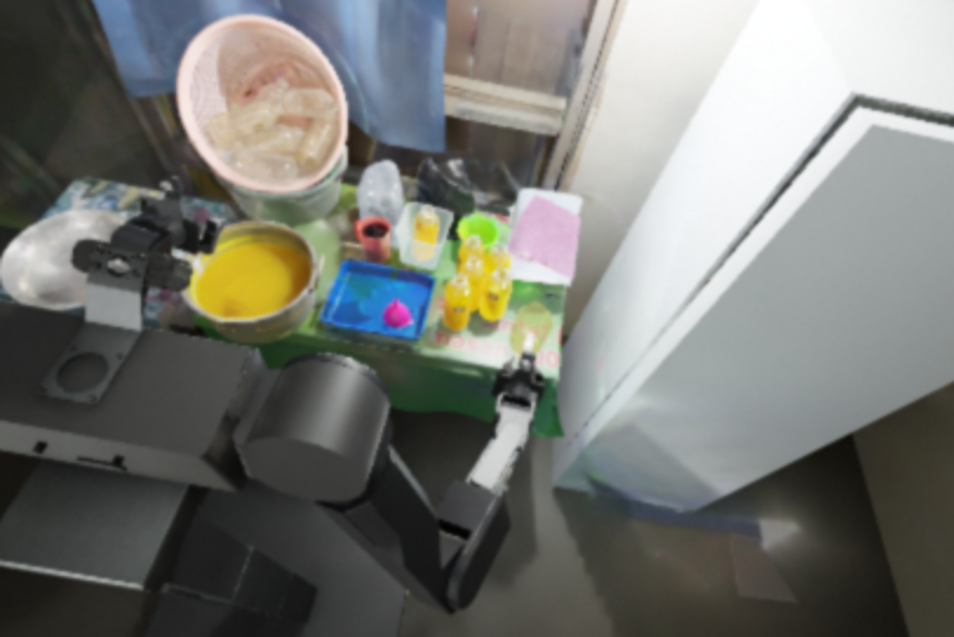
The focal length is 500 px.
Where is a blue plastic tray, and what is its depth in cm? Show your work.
Pixel: (381, 285)
Opposite edges: (331, 289), (429, 309)
Apparent size = sqrt((429 - 331)**2 + (309 - 289)**2) = 100 px
Real size ~ 24.0 cm
Depth = focal length * real size / apparent size = 500 * 24.0 / 100 = 120.0 cm
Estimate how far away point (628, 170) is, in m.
1.405
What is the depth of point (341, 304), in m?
1.192
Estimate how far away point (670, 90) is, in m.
1.201
